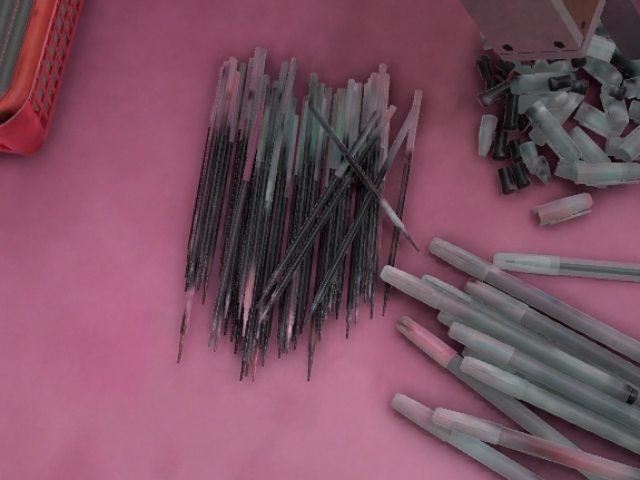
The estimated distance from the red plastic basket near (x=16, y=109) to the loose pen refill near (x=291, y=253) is 162mm.
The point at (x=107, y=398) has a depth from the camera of 568mm.
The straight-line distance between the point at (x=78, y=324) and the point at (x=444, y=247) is 210mm.
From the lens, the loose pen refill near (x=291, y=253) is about 565mm away.
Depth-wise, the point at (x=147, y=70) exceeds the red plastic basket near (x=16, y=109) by 103mm.
